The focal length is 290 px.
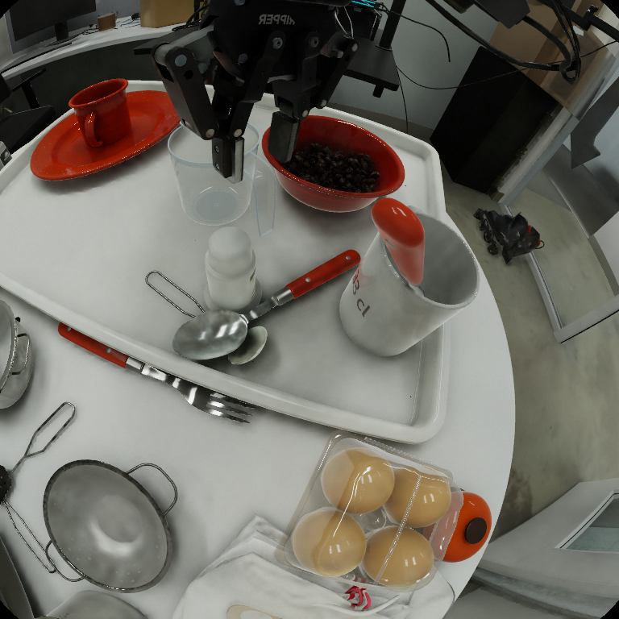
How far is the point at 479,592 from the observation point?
0.575 meters

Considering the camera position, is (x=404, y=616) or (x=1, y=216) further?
(x=1, y=216)

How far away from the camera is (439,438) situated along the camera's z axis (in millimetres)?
228

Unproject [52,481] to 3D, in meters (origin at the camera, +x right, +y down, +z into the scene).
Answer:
(-0.172, 0.115, 0.117)

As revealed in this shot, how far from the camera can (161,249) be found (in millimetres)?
252

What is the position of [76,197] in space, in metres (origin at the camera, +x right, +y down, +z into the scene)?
(-0.285, -0.137, 0.261)

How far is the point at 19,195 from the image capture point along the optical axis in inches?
9.69

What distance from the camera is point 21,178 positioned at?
259 millimetres

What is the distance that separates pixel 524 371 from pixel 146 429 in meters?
1.561

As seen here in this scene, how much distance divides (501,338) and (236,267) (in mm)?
300

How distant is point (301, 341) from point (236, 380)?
0.225 feet

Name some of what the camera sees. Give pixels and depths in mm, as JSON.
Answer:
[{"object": "white bottle", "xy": [236, 278], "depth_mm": 196}, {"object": "round metal container", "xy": [117, 526], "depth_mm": 141}, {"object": "spoon", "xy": [216, 331], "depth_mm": 224}, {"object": "red mug", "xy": [97, 108], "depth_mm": 246}, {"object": "fork", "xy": [194, 395], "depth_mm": 206}]

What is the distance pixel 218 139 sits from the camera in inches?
5.93

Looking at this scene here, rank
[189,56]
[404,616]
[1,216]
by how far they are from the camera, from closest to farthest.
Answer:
[189,56] → [404,616] → [1,216]

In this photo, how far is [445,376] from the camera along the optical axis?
223 mm

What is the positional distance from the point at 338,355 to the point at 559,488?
5.505 feet

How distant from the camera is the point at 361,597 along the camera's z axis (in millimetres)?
125

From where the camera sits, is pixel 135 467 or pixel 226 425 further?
pixel 226 425
